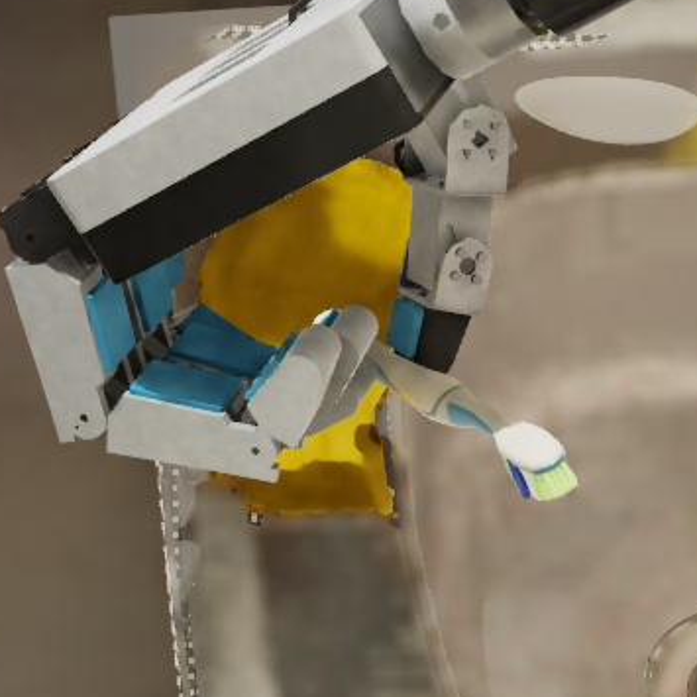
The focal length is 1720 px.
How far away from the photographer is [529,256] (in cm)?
83.4

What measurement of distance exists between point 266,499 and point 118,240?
0.198 metres

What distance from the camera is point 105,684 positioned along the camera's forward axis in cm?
151.8

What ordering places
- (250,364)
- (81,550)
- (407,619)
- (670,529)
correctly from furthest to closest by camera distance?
1. (81,550)
2. (670,529)
3. (407,619)
4. (250,364)

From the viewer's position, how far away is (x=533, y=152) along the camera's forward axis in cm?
82.3

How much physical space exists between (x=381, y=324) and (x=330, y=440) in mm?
66

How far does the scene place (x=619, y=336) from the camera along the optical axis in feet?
2.928

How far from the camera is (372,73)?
46.5 centimetres

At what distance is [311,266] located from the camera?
764 mm

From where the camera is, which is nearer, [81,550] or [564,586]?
[564,586]

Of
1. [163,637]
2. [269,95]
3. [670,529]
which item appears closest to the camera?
[269,95]

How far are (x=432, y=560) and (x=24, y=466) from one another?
0.522 metres

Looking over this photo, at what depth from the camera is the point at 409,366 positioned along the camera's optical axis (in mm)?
598

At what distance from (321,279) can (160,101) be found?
0.228 meters

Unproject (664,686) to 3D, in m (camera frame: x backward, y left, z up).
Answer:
(-0.801, -0.147, -0.157)

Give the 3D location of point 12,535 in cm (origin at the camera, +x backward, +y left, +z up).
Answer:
(-132.9, 25.8, -14.3)

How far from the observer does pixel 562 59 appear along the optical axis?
0.868m

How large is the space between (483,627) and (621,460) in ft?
0.412

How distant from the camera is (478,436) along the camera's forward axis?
87.7 cm

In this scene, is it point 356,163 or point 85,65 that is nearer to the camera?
point 356,163

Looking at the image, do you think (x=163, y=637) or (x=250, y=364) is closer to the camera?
(x=250, y=364)

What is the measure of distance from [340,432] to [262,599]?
3.27 inches

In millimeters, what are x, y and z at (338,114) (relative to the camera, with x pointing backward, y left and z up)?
(-473, 3, 64)
